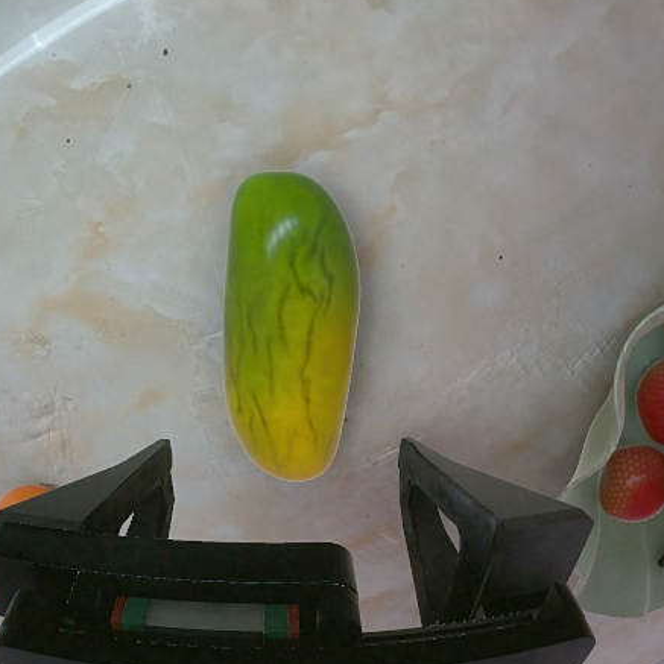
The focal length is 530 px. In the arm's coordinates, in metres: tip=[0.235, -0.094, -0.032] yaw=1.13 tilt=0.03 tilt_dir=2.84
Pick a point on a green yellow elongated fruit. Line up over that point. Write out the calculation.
Green yellow elongated fruit: at (295, 256)
Going straight down, the gripper lands at: (285, 423)
Error right in the picture ≈ 0.003 m
Error up in the picture ≈ 0.062 m
Picture right, in the arm's axes = (cos(yaw), sin(yaw)) = (cos(1.13), sin(1.13)) = (0.427, 0.904)
Picture up, in the arm's axes = (-sin(yaw), cos(yaw)) = (-0.904, 0.427)
Move = error right * picture right + error up * picture up = 0.003 * (0.427, 0.904) + 0.062 * (-0.904, 0.427) = (-0.055, 0.029) m
Target = tip + move = (0.235, -0.094) + (-0.055, 0.029) = (0.180, -0.065) m
Distance to move = sqrt((-0.055)^2 + 0.029^2) = 0.062 m
Already lined up (within 0.02 m)? 0.062 >= 0.02, so no
